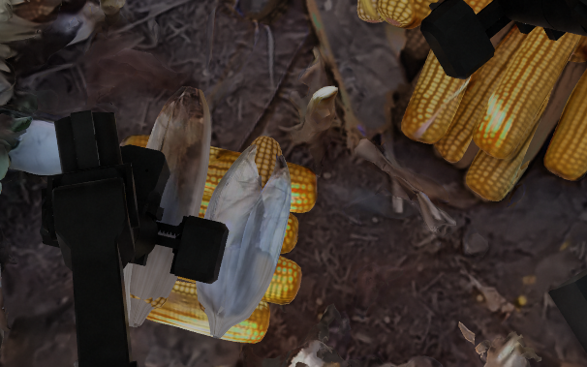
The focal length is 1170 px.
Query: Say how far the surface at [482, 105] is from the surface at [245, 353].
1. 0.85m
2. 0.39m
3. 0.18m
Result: 2
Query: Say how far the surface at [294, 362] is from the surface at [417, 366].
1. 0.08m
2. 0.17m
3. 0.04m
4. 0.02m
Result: 2
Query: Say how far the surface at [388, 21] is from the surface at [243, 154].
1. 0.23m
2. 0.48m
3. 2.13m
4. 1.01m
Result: 1
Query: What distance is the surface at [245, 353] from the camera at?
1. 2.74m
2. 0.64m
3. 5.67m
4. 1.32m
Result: 4
